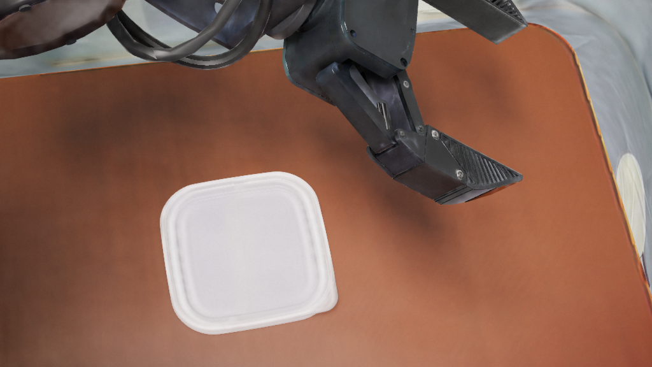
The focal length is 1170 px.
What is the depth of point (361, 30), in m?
0.60
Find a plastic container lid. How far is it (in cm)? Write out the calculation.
Pixel: (262, 267)
Edge pixels: (165, 265), (327, 239)
Size in pixels = sqrt((327 - 165)^2 + (265 - 239)^2) = 164 px
Actual size ≈ 11.6 cm
Distance from the camera = focal length * actual size / size in pixels = 1170 * 11.6 / 164 = 82.8 cm
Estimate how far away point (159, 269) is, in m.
0.83
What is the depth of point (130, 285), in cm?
82.8
